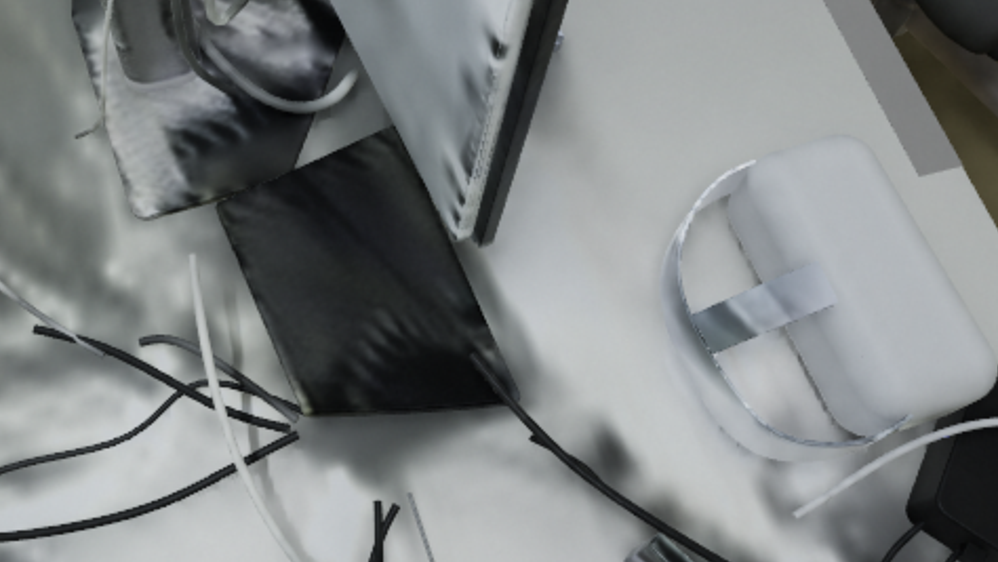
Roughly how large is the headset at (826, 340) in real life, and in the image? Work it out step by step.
True size ≈ 18.5 cm
Edges: (725, 172), (884, 435)
Apparent size = √((884 - 725)² + (435 - 172)²) = 307 px
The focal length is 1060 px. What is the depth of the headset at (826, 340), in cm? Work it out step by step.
Distance from the camera = focal length · true size / apparent size = 1060 · 18.5 / 307 = 63.9 cm
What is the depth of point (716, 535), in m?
0.645
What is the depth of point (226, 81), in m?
0.765
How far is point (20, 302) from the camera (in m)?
0.696
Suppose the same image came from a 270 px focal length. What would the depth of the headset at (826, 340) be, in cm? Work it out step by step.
Distance from the camera = focal length · true size / apparent size = 270 · 18.5 / 307 = 16.3 cm
